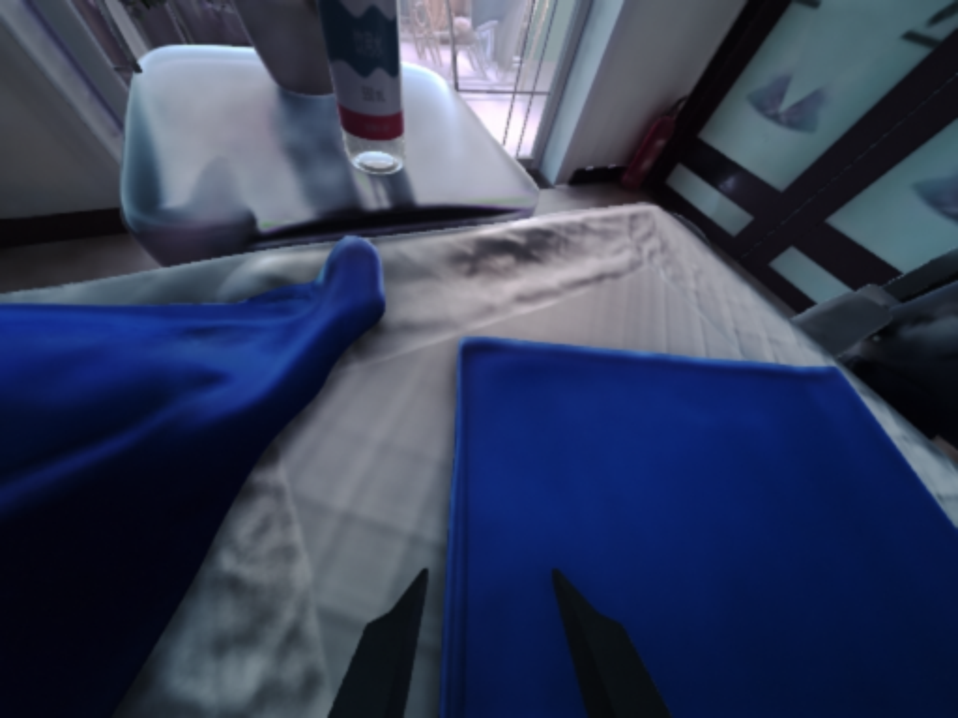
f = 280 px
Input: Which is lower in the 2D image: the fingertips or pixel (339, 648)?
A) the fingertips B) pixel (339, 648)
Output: B
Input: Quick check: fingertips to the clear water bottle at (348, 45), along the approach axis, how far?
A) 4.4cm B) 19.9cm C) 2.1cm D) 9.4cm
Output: D
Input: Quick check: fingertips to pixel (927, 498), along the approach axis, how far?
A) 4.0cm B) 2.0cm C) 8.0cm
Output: C
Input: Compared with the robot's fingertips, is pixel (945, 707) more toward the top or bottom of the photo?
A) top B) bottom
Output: B
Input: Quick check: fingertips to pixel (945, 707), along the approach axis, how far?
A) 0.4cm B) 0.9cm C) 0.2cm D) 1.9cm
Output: D
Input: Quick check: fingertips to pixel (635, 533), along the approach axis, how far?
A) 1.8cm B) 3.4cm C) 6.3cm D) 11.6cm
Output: B
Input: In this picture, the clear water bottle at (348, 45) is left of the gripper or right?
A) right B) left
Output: B
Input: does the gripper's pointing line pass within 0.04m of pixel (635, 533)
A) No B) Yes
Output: A
